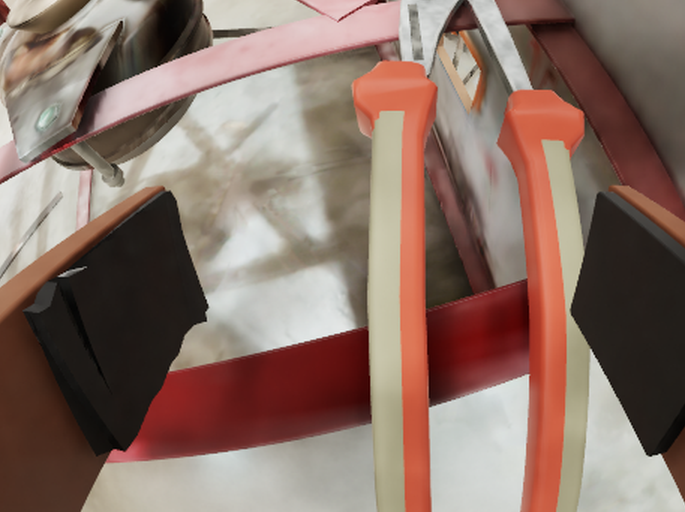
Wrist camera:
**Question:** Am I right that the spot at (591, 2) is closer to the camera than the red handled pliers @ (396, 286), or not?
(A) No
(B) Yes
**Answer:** A

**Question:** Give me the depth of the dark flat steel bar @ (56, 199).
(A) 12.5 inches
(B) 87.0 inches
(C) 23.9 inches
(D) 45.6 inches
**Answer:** C

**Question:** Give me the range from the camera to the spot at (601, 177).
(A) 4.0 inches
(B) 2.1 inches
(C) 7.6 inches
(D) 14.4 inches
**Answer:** C

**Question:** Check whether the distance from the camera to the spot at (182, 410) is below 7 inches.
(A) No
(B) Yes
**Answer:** B

